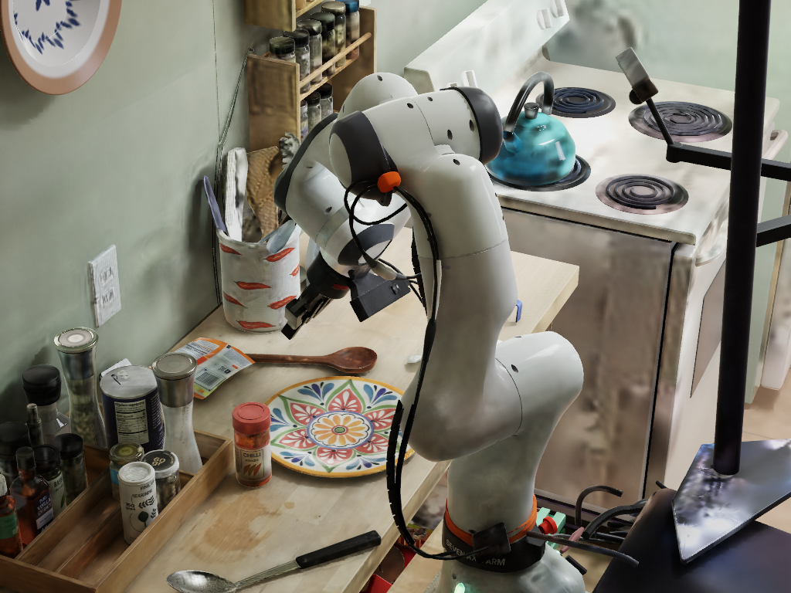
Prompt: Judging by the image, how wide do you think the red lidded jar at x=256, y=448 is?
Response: 5 cm

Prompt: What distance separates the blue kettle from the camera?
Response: 298 cm

